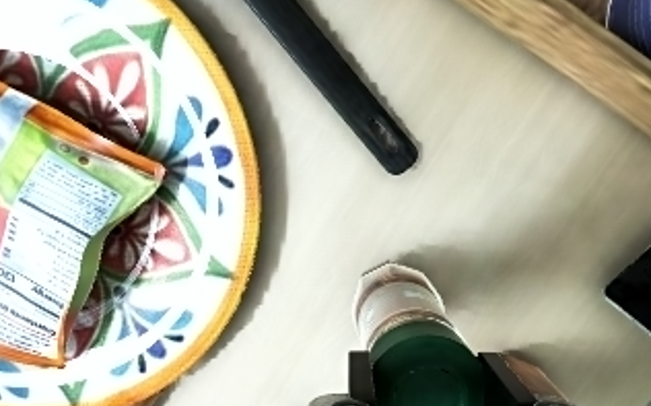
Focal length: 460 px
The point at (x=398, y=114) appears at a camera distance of 25.8 cm.
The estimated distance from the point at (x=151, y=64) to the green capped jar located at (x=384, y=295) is 16.5 cm.
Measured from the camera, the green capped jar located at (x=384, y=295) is 20.1 cm away.
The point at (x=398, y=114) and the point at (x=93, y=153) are 15.8 cm apart.
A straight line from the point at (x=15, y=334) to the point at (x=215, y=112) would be 15.8 cm long.
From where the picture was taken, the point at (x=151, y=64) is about 24.7 cm away.
